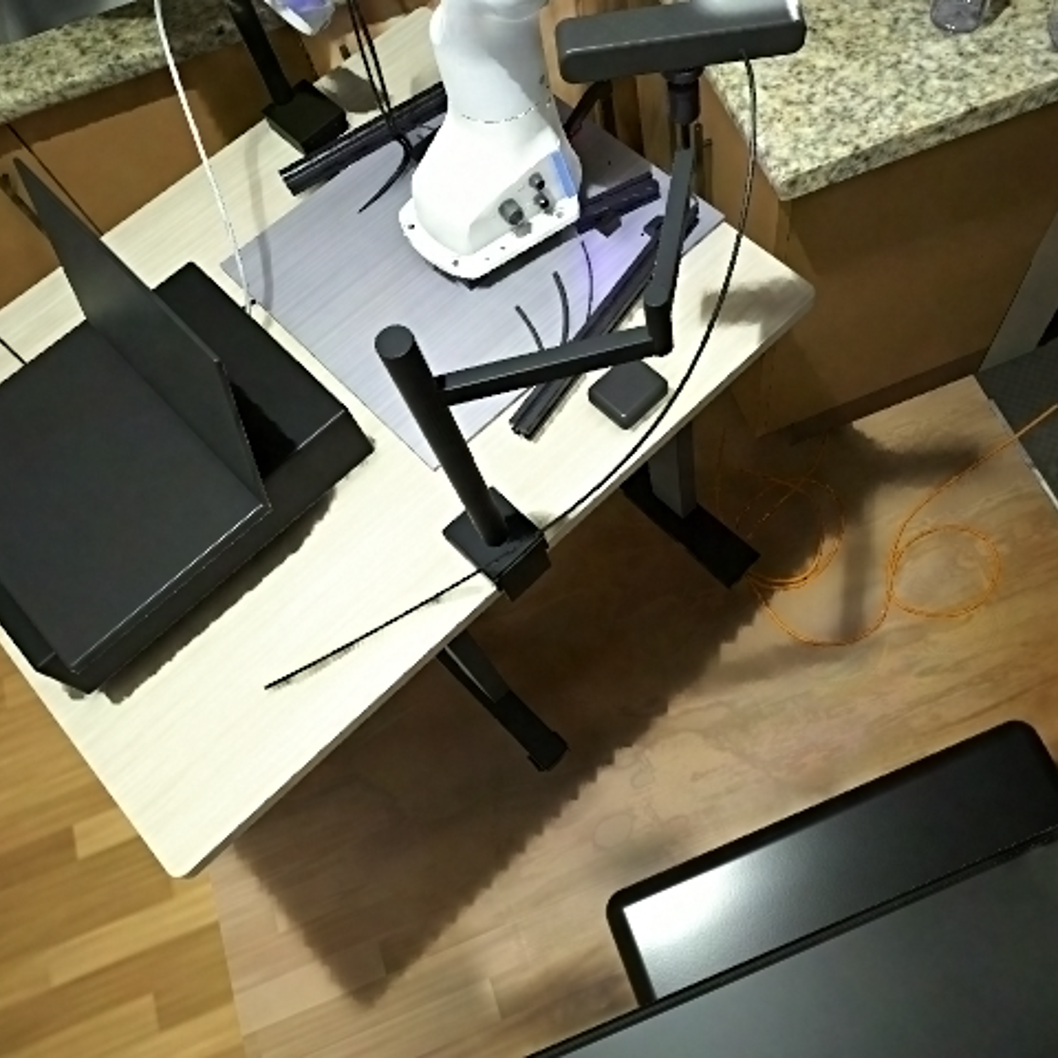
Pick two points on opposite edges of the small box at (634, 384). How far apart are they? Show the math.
Physical size ≈ 7.2 cm
Opposite edges: (605, 414), (651, 368)
Size in pixels = √((651 - 605)² + (414 - 368)²) = 65 px
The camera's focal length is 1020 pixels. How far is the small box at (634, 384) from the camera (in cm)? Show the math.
Distance = focal length · physical size / size in pixels = 1020 · 7.2 / 65 = 113.0 cm
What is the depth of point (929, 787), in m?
1.260
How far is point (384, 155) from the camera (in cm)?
128.8
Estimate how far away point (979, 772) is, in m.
1.262
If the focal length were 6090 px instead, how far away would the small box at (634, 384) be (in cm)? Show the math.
Distance = focal length · physical size / size in pixels = 6090 · 7.2 / 65 = 674.6 cm
